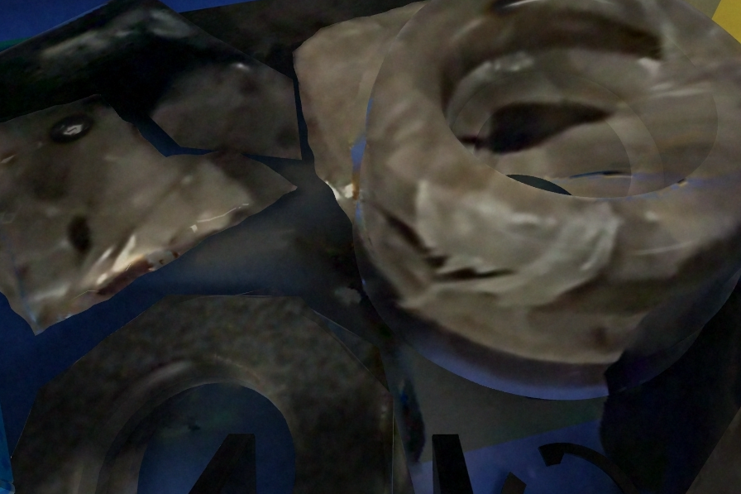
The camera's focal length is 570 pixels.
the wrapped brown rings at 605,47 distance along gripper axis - 2.4 in
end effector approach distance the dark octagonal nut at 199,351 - 1.5 in
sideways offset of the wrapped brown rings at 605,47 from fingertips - 3.5 in to the right
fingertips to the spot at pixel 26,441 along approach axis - 0.8 in
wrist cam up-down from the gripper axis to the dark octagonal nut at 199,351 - 0.7 in up
